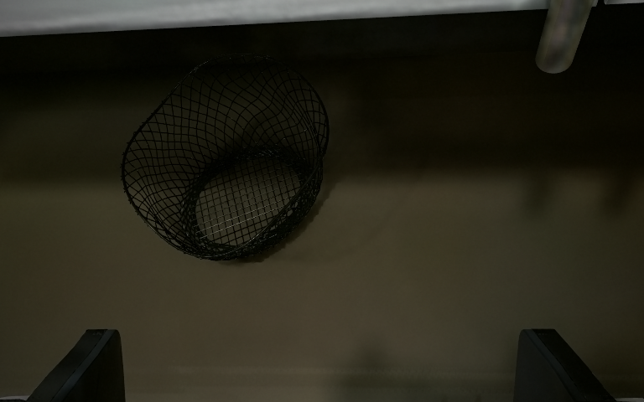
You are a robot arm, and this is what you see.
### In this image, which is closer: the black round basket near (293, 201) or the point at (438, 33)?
black round basket near (293, 201)

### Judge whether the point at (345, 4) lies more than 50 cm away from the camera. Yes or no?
No

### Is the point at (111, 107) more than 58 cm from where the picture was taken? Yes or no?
Yes

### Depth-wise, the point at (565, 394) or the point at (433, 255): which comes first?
point at (565, 394)

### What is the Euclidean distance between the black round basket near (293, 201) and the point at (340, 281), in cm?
11.8

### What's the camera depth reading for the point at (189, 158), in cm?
75.3

